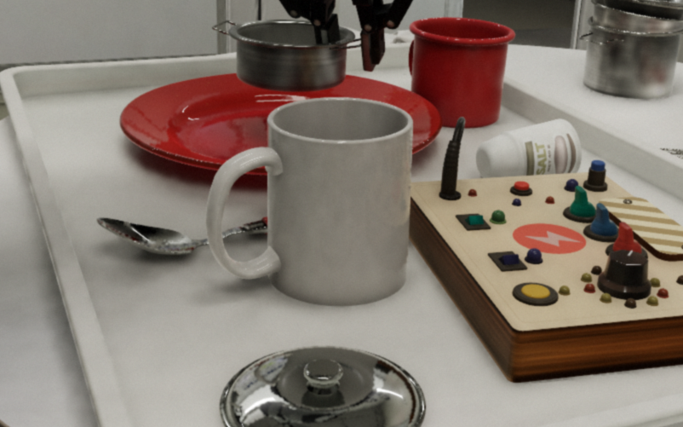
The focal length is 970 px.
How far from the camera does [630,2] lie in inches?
36.64

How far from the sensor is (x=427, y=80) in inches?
32.50

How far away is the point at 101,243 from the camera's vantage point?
1.984ft

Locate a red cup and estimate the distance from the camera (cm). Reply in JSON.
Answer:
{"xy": [473, 54], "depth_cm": 80.4}

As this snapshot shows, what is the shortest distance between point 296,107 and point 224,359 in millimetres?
157

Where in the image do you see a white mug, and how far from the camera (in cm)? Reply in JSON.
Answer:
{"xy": [352, 188], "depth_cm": 50.8}

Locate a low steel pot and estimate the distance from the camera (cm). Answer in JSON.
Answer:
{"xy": [302, 60], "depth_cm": 72.5}

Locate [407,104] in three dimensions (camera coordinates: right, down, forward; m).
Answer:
(0.057, -0.093, 0.824)

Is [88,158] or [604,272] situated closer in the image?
[604,272]

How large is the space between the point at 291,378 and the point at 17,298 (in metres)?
0.18

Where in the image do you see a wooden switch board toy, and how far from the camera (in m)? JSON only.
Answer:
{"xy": [535, 312], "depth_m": 0.474}

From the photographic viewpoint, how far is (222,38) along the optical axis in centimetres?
190.7

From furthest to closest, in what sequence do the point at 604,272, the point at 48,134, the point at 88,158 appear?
1. the point at 48,134
2. the point at 88,158
3. the point at 604,272

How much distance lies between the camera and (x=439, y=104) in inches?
32.52

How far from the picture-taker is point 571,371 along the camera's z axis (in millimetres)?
473

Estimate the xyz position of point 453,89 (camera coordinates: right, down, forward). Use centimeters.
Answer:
(9.5, -10.6, 81.7)

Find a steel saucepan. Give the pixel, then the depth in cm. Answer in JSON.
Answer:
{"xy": [619, 20], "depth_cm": 93.5}

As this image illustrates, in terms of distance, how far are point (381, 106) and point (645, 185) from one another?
261 millimetres

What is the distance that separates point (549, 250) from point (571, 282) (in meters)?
0.04

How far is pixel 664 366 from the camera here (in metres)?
0.48

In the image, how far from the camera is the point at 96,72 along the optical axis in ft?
2.93

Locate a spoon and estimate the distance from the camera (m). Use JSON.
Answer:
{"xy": [141, 235], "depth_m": 0.599}

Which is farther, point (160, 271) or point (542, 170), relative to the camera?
point (542, 170)
